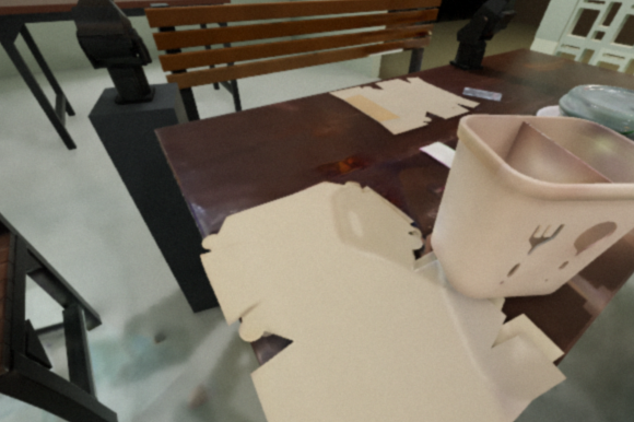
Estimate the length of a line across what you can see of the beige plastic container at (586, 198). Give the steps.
Physical span: about 14.4 cm
Edge pixels: (561, 286), (565, 117)
Apparent span = sqrt((565 - 561)^2 + (286 - 117)^2) = 169 px
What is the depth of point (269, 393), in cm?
19.4
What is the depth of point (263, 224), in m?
0.310
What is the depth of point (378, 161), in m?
0.428
